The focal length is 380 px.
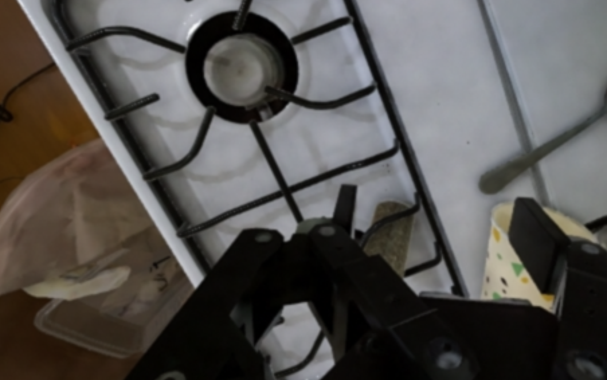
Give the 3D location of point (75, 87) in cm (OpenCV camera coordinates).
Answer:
(-18.7, -9.1, 35.5)

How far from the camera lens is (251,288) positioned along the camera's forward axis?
0.333 ft

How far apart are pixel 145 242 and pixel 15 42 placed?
1166mm

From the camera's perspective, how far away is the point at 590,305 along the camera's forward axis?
80mm

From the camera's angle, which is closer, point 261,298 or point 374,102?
point 261,298

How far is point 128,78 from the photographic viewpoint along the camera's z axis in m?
0.369

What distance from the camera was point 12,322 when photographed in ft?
1.946

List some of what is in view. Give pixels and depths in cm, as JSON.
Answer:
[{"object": "burner cap", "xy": [249, 54], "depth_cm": 33.3}]

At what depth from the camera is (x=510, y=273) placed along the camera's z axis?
299 mm

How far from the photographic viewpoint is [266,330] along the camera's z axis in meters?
0.117

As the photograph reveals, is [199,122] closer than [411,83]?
No

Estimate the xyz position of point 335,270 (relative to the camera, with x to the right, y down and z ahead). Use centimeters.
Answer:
(1.0, 2.0, 10.2)

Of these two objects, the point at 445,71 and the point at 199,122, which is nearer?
the point at 445,71

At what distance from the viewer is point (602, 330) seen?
7.3cm

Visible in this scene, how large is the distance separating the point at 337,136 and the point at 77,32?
0.238 m

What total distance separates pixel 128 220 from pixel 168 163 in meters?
0.180

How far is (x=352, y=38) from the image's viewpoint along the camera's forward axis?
1.056ft

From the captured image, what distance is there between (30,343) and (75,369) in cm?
7.2
